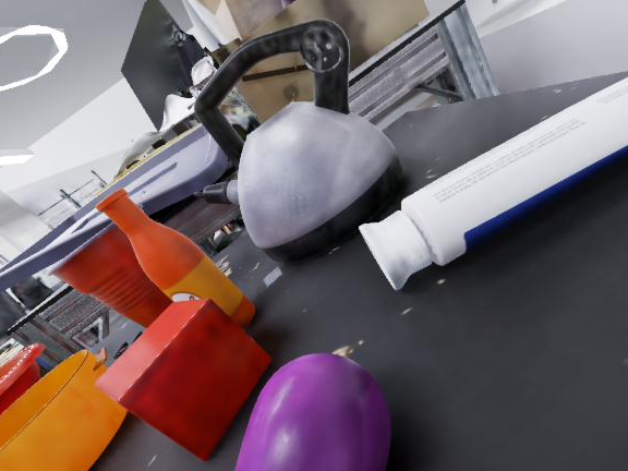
Operator: the camera and the surface at column 204, row 279 more than 0.097 metres apart?
Robot: Yes
Operator: whats closer to the camera the grey kettle @ column 321, row 170 or the white tube @ column 552, row 161
Robot: The white tube
Operator: Can you tell how far the red cube block @ column 172, row 359 is from the camera (metres)?
Robot: ~0.131 metres
Operator: Say the depth of the surface at column 309, row 351. Report lengths in metres.
Robot: ~0.150 metres
Operator: Which would the camera see as farther away: the surface at column 570, row 446 or the surface at column 104, row 407?
Robot: The surface at column 104, row 407
Operator: how far away is the surface at column 543, row 155 from the camera in this shot
Report lengths in metres.
Robot: ~0.116 metres
Operator: From where this photo was taken, how far away is the surface at column 579, row 159 (metres)?
Robot: ~0.113 metres
